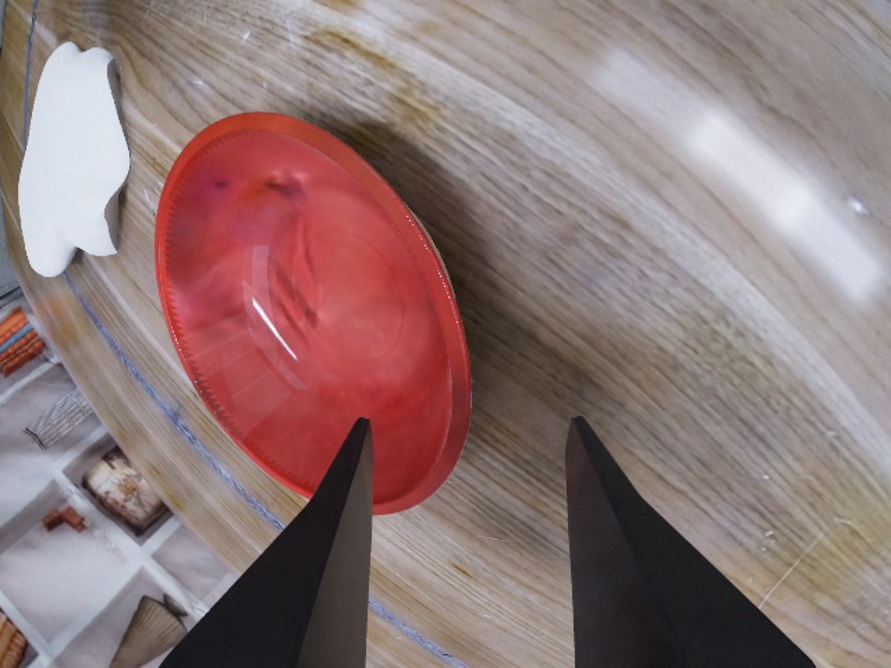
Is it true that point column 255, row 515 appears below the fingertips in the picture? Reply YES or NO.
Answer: YES
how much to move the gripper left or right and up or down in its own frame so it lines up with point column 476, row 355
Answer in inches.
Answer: Right: 0.3 in, then down: 0.8 in
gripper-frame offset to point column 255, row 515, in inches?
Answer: Left: 7.0 in, then down: 9.4 in, then forward: 7.0 in
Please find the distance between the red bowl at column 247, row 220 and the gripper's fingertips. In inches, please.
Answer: Approx. 6.1 in
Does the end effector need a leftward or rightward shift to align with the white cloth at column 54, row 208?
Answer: Left
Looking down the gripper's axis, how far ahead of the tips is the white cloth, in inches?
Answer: Approx. 8.3 in
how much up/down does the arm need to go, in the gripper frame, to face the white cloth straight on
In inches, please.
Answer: Up: 1.7 in
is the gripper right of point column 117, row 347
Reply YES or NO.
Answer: YES
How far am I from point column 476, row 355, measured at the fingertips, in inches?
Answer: Approx. 3.2 in
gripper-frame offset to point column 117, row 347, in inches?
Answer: Left: 13.4 in, then down: 4.3 in, then forward: 10.1 in
